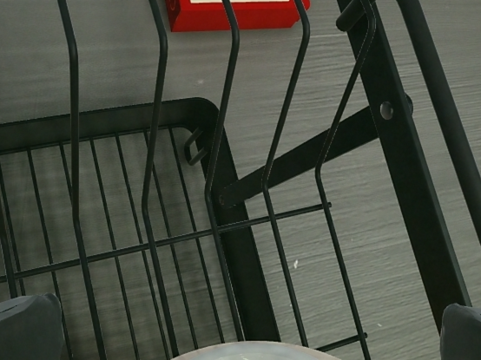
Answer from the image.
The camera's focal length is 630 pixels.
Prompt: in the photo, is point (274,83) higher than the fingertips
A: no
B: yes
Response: B: yes

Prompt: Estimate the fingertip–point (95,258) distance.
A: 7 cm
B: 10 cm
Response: B: 10 cm

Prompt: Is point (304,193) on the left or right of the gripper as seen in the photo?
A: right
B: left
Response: A: right

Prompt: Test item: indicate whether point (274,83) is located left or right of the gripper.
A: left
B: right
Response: B: right

